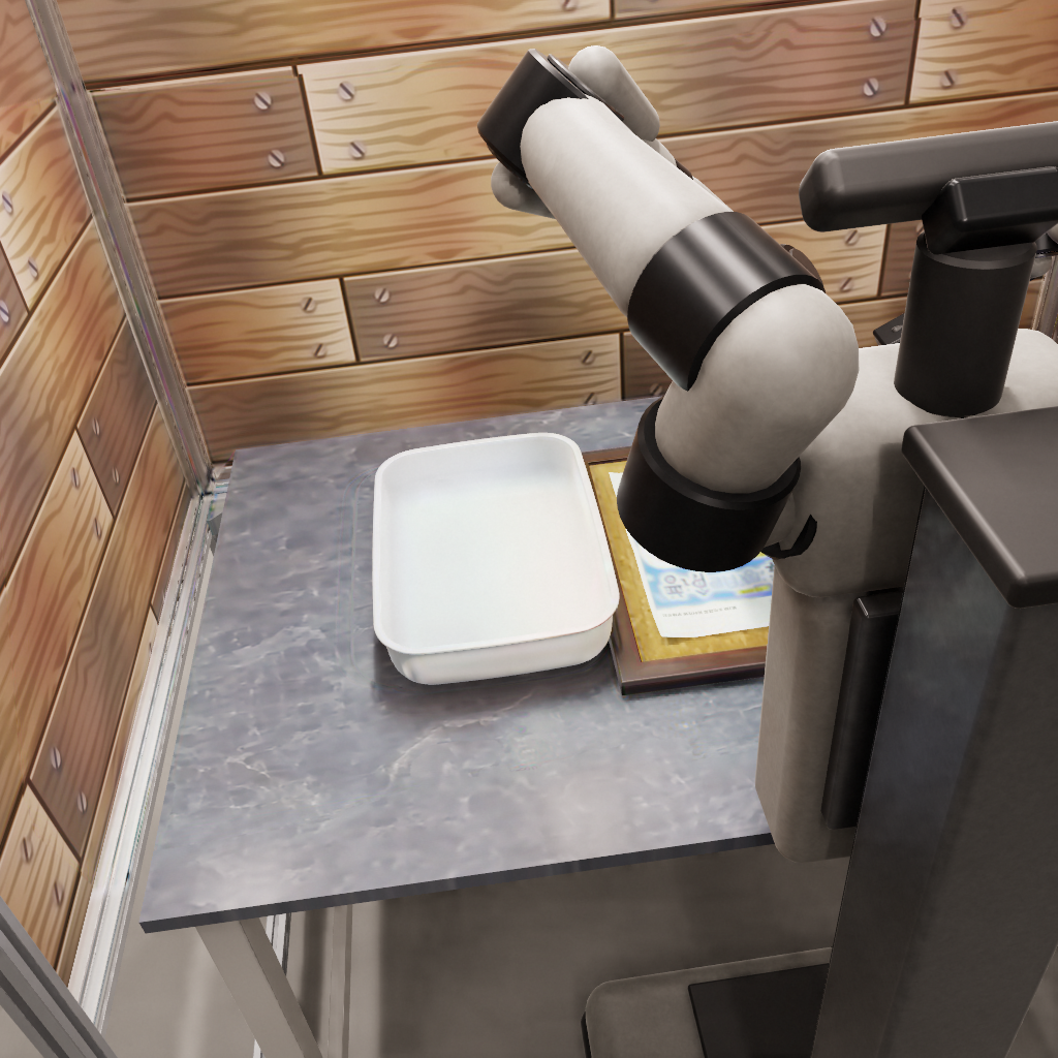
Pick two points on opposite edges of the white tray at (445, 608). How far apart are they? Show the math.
True size: about 25.2 cm
Edge pixels: (373, 574), (606, 541)
Size in pixels = sqrt((606 - 373)^2 + (574 - 541)^2) = 235 px
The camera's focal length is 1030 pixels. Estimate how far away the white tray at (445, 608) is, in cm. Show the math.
Distance = focal length * true size / size in pixels = 1030 * 25.2 / 235 = 110.5 cm
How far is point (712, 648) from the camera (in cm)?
104.9
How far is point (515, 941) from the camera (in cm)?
163.7
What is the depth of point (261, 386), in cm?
138.3
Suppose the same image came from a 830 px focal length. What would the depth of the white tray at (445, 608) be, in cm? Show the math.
Distance = focal length * true size / size in pixels = 830 * 25.2 / 235 = 89.0 cm
